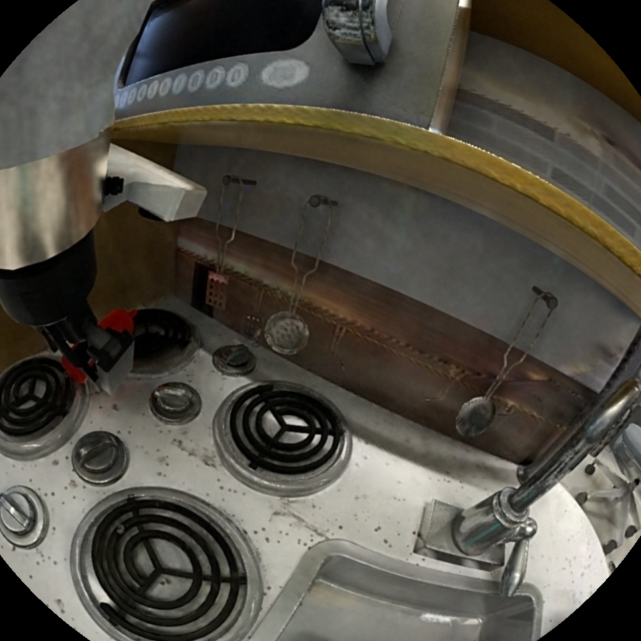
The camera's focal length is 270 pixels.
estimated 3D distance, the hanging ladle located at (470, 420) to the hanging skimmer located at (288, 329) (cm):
19.2
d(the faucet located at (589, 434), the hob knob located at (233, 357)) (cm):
33.1
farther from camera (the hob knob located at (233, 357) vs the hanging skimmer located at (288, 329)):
hob knob
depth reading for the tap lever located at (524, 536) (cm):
12.9
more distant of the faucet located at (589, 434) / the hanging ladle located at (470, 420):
hanging ladle
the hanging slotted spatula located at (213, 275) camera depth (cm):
27.0
